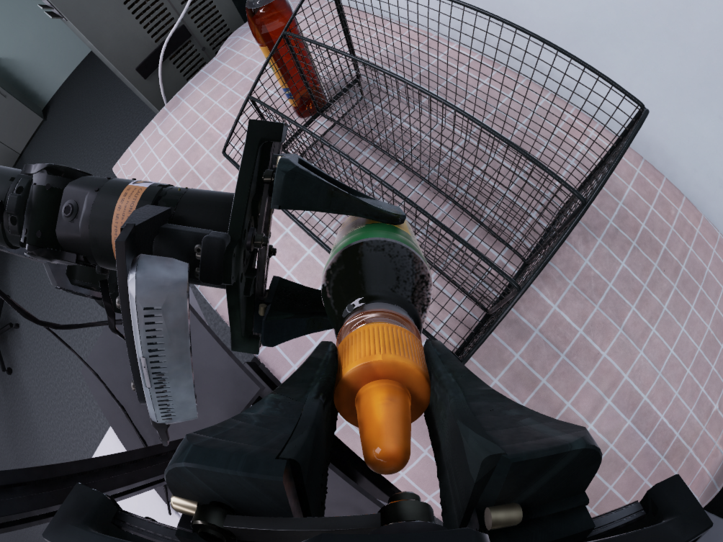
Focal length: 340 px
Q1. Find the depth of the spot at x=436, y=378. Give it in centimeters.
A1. 8.9cm

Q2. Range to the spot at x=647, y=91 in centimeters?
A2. 30.0cm

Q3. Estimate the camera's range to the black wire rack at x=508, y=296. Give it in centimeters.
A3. 26.8cm

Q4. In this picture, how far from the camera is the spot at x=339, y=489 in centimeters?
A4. 34.2cm

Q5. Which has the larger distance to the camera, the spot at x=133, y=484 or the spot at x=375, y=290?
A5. the spot at x=133, y=484

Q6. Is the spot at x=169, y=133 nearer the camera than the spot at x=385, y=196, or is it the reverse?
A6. the spot at x=385, y=196

